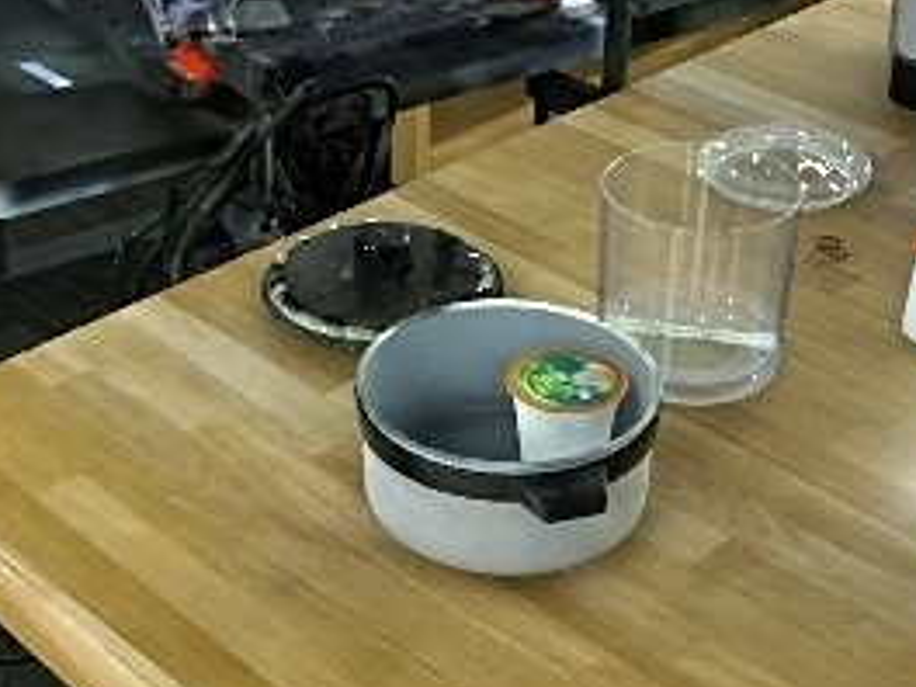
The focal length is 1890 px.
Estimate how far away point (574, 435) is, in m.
0.795
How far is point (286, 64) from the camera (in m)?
1.173
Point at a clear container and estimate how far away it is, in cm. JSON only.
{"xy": [685, 216], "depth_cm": 90.5}
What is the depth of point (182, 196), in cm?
114.3
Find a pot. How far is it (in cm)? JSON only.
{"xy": [463, 428], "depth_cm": 85.5}
